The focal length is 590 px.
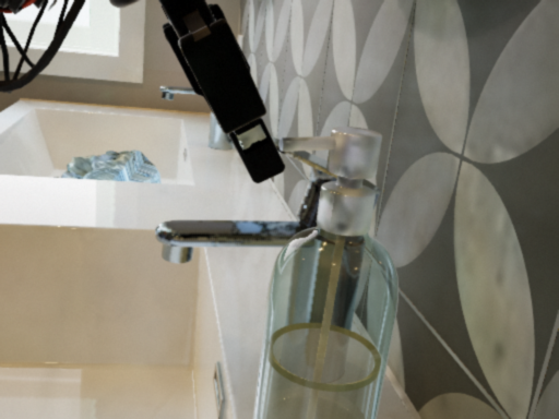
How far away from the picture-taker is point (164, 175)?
1339 mm

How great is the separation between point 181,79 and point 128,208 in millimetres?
782

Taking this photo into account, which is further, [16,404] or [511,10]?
[16,404]

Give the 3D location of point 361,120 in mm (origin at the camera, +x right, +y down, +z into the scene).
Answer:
(74, -80, 531)

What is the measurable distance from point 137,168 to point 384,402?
0.820 metres

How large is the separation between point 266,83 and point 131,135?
18.24 inches

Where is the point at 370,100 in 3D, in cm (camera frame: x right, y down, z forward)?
(7.9, -9.4, 51.2)

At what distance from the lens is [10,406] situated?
54.6 cm

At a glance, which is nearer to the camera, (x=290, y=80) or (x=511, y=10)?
(x=511, y=10)

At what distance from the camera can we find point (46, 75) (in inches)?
54.69

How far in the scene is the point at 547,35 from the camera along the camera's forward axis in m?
0.281

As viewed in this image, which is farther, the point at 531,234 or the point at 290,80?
the point at 290,80

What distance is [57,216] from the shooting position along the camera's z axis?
68.3 cm

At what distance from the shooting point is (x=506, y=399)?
300 mm

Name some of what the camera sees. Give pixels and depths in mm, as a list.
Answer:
- chrome tap (170, 231): 381 mm
- clear glass soap dispenser (325, 270): 307 mm

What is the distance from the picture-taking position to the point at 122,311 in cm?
64.3

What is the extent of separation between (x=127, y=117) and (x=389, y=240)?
1.027 meters

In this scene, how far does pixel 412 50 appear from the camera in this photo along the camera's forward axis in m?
0.432
